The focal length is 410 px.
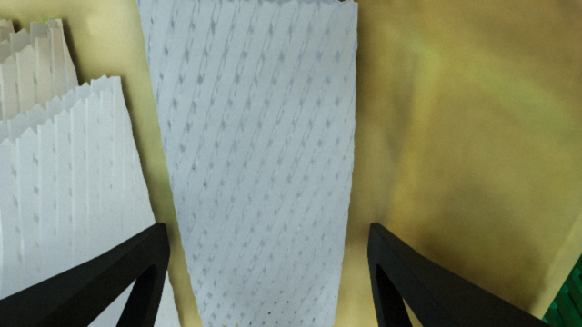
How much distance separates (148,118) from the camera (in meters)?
0.127

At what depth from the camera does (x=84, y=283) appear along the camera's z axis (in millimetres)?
92

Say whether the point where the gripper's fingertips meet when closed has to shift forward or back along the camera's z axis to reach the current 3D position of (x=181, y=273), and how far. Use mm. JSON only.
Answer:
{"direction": "forward", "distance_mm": 23}

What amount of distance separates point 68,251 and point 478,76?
112 millimetres

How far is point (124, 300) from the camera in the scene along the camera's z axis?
134mm

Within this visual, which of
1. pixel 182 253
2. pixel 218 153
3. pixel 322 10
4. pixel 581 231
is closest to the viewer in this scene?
pixel 581 231

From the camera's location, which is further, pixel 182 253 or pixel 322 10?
pixel 182 253

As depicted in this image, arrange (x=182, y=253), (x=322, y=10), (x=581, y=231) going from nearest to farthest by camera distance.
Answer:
(x=581, y=231) → (x=322, y=10) → (x=182, y=253)

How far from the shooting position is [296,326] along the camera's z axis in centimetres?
17.7

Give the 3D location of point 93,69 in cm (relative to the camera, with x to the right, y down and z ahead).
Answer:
(-5.7, -2.7, 11.7)

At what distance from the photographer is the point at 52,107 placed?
102 mm

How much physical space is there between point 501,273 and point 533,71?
4.8cm

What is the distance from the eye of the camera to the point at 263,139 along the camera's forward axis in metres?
0.121

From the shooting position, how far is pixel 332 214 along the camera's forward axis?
5.58 inches

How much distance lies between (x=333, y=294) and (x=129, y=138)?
0.101 metres

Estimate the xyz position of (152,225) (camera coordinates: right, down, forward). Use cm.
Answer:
(-4.7, 2.1, 13.7)

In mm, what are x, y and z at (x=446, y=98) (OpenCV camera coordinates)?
(42, -17, 109)

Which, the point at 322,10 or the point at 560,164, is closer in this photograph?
the point at 560,164

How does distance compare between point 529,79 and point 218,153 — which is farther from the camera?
point 218,153

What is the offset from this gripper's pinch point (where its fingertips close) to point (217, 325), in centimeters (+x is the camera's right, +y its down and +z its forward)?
(-2.3, 4.2, 2.6)

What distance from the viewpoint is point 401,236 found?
0.475ft

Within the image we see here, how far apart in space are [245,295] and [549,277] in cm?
11.1

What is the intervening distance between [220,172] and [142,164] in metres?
0.029

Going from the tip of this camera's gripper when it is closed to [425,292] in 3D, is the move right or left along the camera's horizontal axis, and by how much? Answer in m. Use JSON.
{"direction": "right", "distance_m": 0.038}

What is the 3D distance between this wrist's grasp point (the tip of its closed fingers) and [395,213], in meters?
0.047

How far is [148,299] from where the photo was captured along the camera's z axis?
0.128 m

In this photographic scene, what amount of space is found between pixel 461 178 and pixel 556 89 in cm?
4.0
